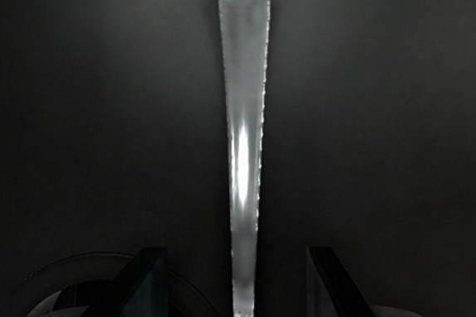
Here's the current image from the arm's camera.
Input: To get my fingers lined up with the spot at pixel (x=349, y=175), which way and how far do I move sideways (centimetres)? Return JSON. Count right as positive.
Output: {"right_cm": 4}
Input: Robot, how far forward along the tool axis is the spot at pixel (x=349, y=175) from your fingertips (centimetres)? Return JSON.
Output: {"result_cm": 1}
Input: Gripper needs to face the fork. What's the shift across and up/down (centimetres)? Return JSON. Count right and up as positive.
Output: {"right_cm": 0, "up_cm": 6}
